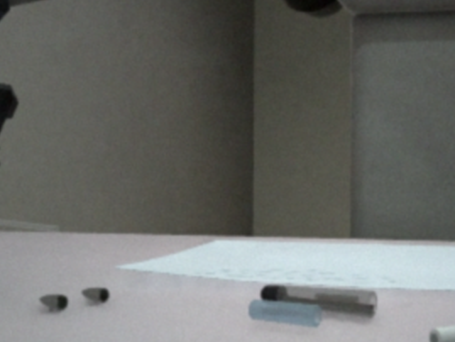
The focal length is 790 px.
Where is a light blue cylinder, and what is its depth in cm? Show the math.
Location: (268, 312)
Edge pixels: (248, 309), (321, 316)
Apparent size = √((321 - 248)² + (316 - 309)²) = 73 px
Real size ≈ 3.4 cm
Depth = focal length × real size / apparent size = 790 × 3.4 / 73 = 36.8 cm
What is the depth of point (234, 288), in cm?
45.9
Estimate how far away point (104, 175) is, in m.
2.074
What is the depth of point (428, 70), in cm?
85.2
